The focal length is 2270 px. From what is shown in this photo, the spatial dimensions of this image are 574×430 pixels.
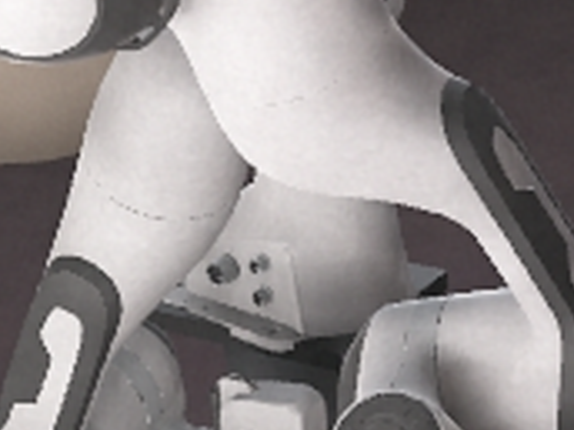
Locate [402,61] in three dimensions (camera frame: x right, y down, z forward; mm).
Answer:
(62, -83, 1228)

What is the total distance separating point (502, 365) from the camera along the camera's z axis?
1324 millimetres

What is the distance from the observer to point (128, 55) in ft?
4.770

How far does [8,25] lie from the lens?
1116 mm

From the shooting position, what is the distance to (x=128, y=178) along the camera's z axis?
1480mm

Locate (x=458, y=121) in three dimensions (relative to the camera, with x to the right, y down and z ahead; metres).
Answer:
(0.093, -0.051, 1.231)

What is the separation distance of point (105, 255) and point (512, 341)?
0.322m

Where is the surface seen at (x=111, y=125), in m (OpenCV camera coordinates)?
(-0.112, -0.058, 1.469)

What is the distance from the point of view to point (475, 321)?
4.402 ft

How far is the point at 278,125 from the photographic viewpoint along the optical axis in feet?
3.970

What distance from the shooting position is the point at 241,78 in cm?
119.6

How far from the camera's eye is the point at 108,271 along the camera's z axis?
1522 millimetres

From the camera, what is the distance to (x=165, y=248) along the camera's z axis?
151.7 cm
